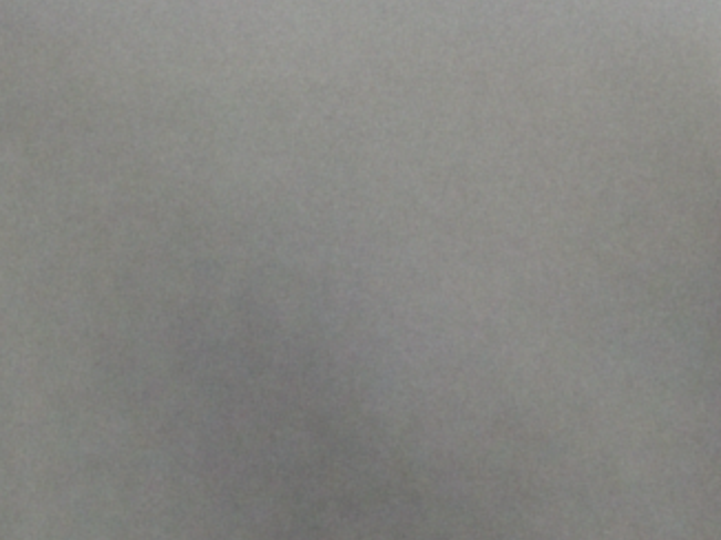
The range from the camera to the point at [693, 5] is 13.3cm.
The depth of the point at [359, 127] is 13.6cm.
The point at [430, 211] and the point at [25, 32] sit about 3.6cm from each other.
